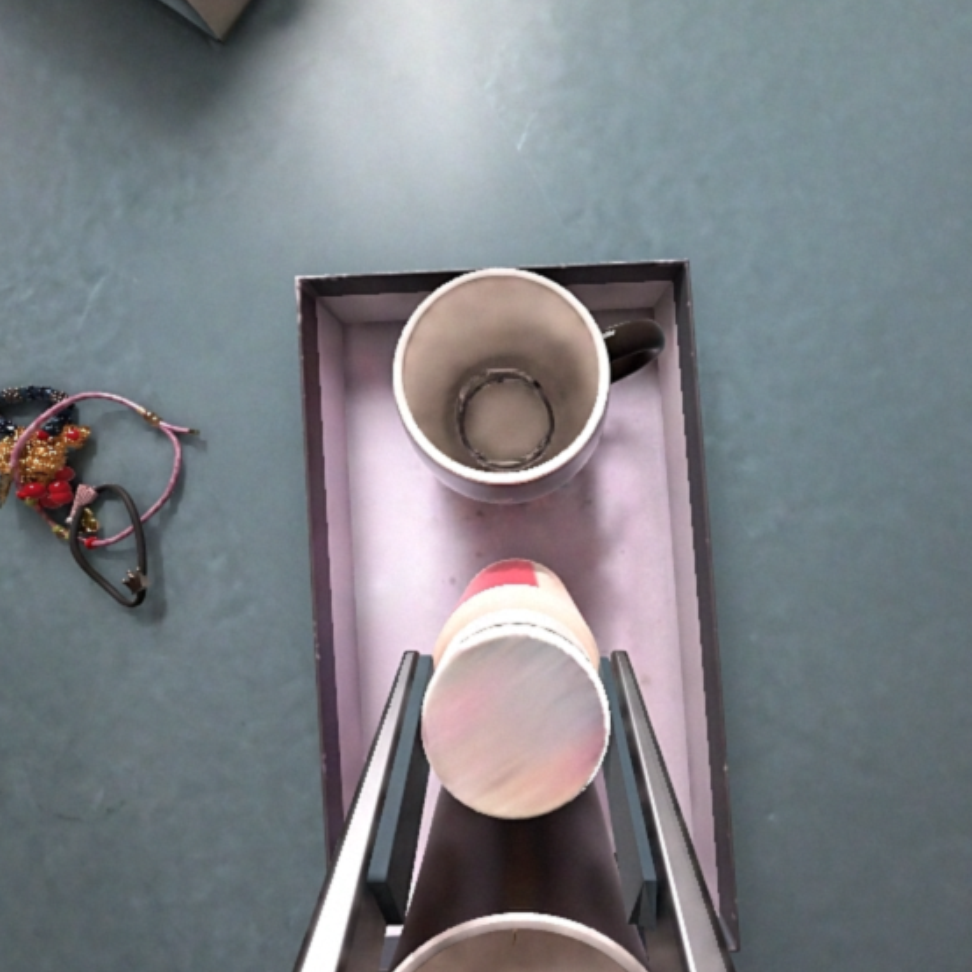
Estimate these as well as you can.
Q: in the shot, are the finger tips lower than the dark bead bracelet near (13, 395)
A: yes
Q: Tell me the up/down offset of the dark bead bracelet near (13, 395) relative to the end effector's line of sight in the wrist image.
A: up by 0.029 meters
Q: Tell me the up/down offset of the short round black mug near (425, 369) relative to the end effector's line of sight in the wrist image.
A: up by 0.047 meters
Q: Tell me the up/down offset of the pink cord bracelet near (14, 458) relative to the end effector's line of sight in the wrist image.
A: up by 0.008 meters
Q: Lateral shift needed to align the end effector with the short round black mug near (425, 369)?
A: left by 0.040 meters
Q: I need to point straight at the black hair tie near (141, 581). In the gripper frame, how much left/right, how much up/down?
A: left by 0.181 meters / down by 0.045 meters
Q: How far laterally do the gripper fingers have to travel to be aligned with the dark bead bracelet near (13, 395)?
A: left by 0.252 meters
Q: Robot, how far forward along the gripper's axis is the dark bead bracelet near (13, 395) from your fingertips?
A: ~0.141 meters
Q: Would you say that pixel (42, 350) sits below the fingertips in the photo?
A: no
